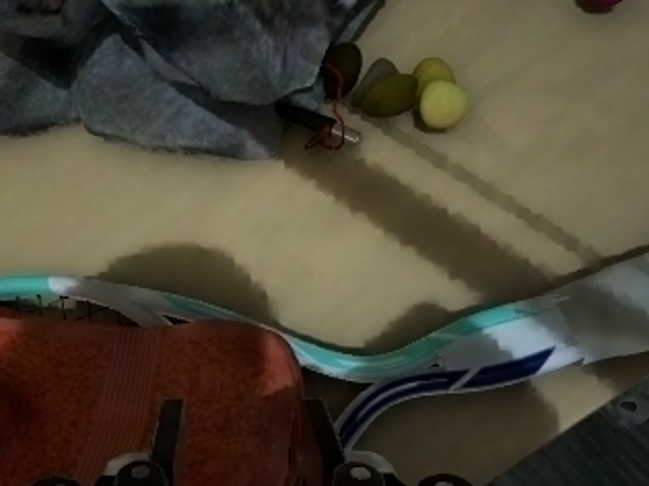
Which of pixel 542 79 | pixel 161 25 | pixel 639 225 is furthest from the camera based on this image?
pixel 542 79

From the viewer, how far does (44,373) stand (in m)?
0.208

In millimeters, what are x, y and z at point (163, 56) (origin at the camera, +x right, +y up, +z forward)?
(-71, 80, 200)

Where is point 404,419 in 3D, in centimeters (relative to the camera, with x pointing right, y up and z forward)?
(3.3, -8.2, 22.9)

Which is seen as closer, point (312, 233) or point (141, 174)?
point (312, 233)

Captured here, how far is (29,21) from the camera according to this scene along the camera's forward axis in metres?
0.229

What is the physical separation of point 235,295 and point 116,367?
0.076m

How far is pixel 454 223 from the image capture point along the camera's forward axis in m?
0.260

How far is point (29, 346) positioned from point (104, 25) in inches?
8.46

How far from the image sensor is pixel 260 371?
0.195 m

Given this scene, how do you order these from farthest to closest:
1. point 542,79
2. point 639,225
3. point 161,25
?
point 542,79, point 639,225, point 161,25

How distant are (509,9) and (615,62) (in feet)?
0.200

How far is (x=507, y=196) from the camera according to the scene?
0.262 meters

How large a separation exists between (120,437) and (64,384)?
41 millimetres

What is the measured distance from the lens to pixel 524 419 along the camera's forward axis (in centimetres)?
22.5

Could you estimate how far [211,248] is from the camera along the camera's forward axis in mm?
272

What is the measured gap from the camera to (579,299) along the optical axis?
21.4cm

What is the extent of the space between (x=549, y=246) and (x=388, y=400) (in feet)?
0.353

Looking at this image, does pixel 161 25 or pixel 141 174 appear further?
pixel 141 174

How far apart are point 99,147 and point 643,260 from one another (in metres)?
0.300

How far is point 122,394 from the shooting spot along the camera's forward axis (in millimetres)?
202

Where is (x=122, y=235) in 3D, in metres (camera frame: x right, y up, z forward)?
(-0.129, 0.005, 0.282)
